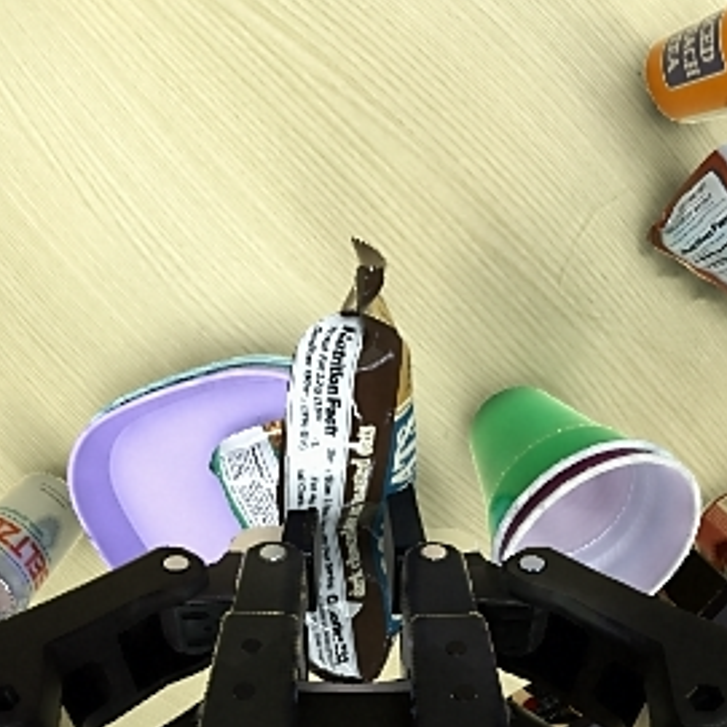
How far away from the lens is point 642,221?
10.78 inches

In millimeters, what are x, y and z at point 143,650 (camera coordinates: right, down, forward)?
(-44, 62, 90)

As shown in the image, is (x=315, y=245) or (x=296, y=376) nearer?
(x=296, y=376)

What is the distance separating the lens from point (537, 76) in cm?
24.6

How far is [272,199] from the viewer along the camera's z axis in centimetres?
26.2

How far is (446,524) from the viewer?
32.9cm

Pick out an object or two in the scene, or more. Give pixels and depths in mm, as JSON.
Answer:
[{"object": "green cup", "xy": [508, 446], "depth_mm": 234}, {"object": "seltzer can", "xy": [28, 521], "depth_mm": 257}]

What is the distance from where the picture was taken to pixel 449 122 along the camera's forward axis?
253mm

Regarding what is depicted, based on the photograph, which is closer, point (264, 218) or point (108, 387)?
point (264, 218)

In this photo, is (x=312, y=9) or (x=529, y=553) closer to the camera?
(x=529, y=553)

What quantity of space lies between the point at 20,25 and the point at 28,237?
14.0cm

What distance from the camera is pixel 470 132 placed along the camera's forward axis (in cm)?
25.5

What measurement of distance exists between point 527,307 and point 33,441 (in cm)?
33.4

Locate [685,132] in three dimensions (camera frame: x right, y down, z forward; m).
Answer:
(0.209, -0.134, 0.257)

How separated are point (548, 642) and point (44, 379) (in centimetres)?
31.5

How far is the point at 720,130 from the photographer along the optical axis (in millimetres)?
257

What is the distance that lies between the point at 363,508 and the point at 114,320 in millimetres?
222

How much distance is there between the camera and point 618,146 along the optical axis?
259mm
